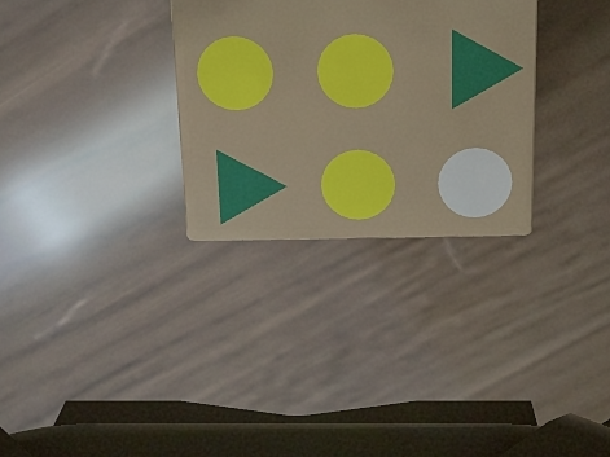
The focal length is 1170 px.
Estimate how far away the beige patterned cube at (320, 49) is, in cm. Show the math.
Physical size ≈ 5.6 cm
Edges: (173, 52), (535, 46)
Size in the image = √((535 − 173)² + (52 − 46)²) = 362 px
Depth = focal length × physical size ÷ size in the image = 1170 × 5.6 ÷ 362 = 18.1 cm
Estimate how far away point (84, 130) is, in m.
0.24
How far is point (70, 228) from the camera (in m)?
0.25
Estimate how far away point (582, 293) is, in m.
0.25
